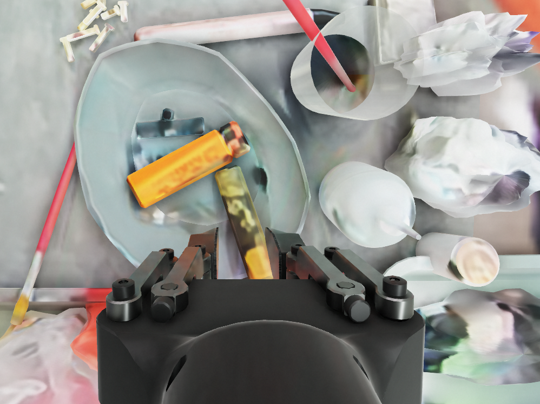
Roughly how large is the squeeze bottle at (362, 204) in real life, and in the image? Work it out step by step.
Real span ≈ 5.8 cm
Edge pixels: (323, 212), (412, 194)
Span in pixels = sqrt((412 - 323)^2 + (212 - 194)^2) = 91 px
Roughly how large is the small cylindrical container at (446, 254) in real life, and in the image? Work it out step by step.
Real span ≈ 5.2 cm
Edge pixels: (417, 242), (498, 269)
Span in pixels = sqrt((498 - 417)^2 + (269 - 242)^2) = 85 px
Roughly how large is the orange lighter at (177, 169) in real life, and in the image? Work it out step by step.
Real span ≈ 8.1 cm
Edge pixels: (133, 193), (243, 134)
Span in pixels = sqrt((243 - 133)^2 + (193 - 134)^2) = 125 px
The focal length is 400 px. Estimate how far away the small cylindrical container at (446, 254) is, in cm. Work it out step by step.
Distance = focal length * real span / span in pixels = 400 * 5.2 / 85 = 24.5 cm
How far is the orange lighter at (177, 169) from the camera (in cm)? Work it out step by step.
Distance = focal length * real span / span in pixels = 400 * 8.1 / 125 = 25.9 cm
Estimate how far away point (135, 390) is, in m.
0.101
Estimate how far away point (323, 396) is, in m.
0.066
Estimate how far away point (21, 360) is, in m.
0.237
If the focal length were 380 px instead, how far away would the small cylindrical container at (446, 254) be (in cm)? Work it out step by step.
Distance = focal length * real span / span in pixels = 380 * 5.2 / 85 = 23.2 cm
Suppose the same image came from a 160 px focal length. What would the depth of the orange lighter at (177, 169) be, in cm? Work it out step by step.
Distance = focal length * real span / span in pixels = 160 * 8.1 / 125 = 10.4 cm
